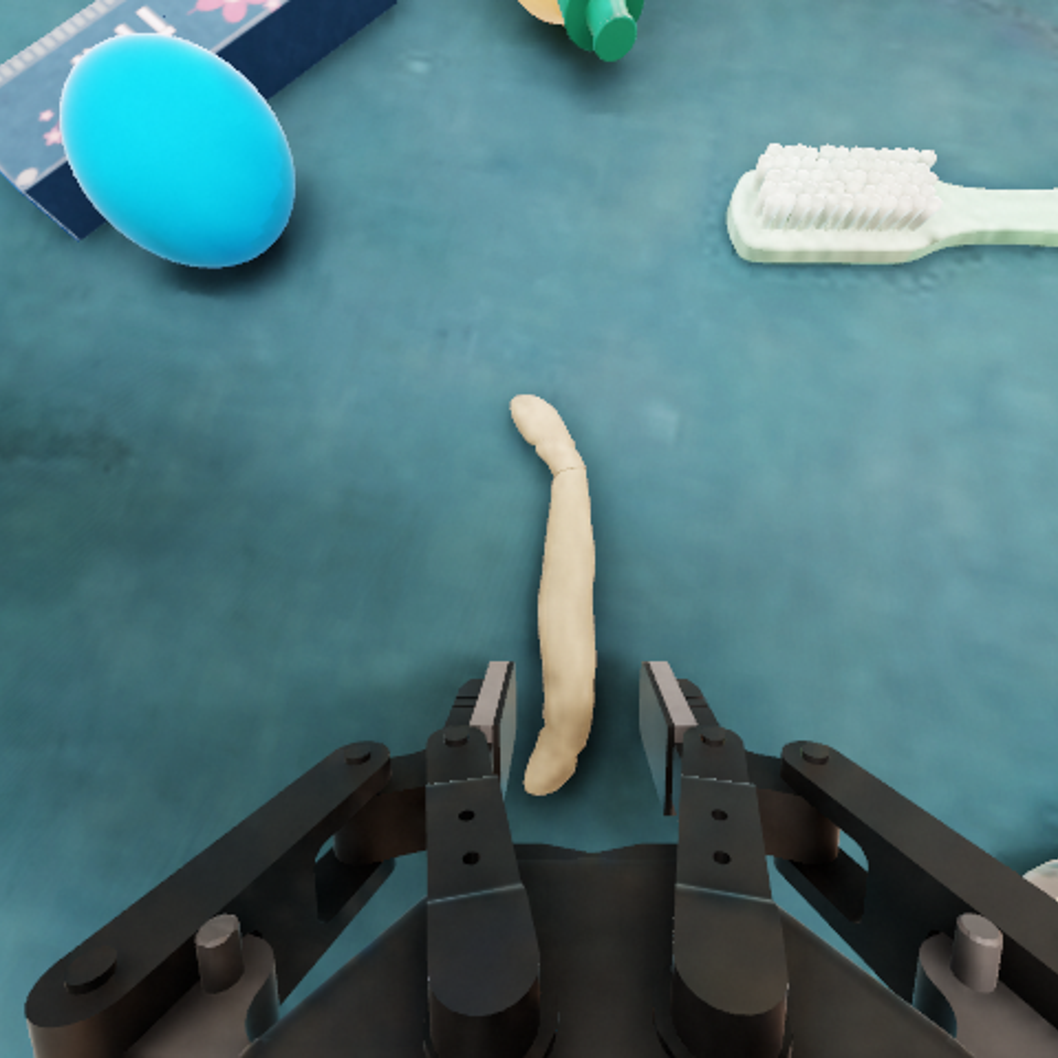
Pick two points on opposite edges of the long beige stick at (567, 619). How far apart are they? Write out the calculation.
Physical span ≈ 9.8 cm
Edges: (555, 791), (579, 467)
Span in pixels = √((579 - 555)² + (791 - 467)²) = 325 px
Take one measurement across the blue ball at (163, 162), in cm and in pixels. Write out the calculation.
Physical span ≈ 5.9 cm
Edges: (107, 220), (246, 80)
Span in pixels = √((246 - 107)² + (220 - 80)²) = 197 px
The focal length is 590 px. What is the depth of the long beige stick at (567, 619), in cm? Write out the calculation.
Distance from the camera = focal length × physical span / span in pixels = 590 × 9.8 / 325 = 17.8 cm
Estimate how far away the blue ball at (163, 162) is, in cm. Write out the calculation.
Distance from the camera = focal length × physical span / span in pixels = 590 × 5.9 / 197 = 17.7 cm
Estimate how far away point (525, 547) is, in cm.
19.4
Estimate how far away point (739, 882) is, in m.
0.077
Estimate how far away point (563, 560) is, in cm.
17.9
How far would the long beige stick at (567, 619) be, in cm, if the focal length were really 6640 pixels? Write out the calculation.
Distance from the camera = focal length × physical span / span in pixels = 6640 × 9.8 / 325 = 200.2 cm
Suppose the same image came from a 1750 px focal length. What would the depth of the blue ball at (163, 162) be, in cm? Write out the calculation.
Distance from the camera = focal length × physical span / span in pixels = 1750 × 5.9 / 197 = 52.4 cm
